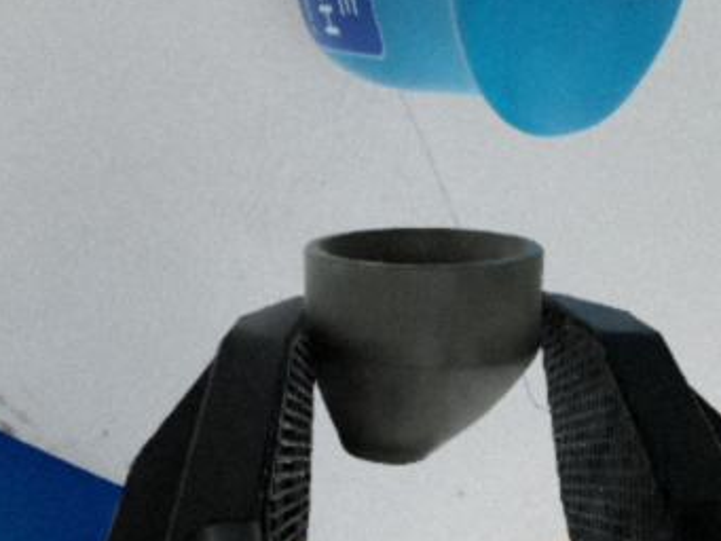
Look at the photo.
What's the range from the camera to the blue detergent bottle seen at (540, 13)? Reply in plain English.
Answer:
From the viewpoint of this photo, the blue detergent bottle seen at (540, 13) is 124 mm away.
Estimate the distance from the camera to the spot at pixel (402, 269). Reply in plain English.
Answer:
The camera's distance to the spot at pixel (402, 269) comes out to 81 mm.
Find the depth of the spot at pixel (660, 389). Reply in plain English.
Answer:
In this image, the depth of the spot at pixel (660, 389) is roughly 66 mm.
How far from the camera would you say the spot at pixel (447, 22) is? Reply in plain English.
Answer:
From the lens, the spot at pixel (447, 22) is about 151 mm away.
